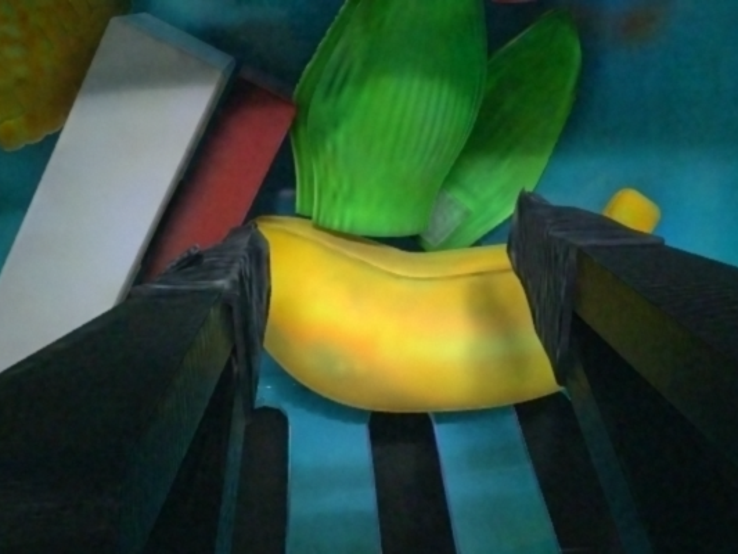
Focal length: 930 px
camera-to-husk leaf at pixel (x=375, y=83) distance	16.4 cm
the spot at pixel (x=499, y=231) range from camera	20.6 cm
more distant of the spot at pixel (x=477, y=521) / the spot at pixel (x=129, y=486)	the spot at pixel (x=477, y=521)
camera range to the spot at pixel (x=351, y=144)	17.1 cm
camera-to-spot at pixel (x=28, y=54) distance	15.6 cm
3D distance between the spot at pixel (x=351, y=144) and the husk leaf at pixel (x=375, y=83)	1.3 cm
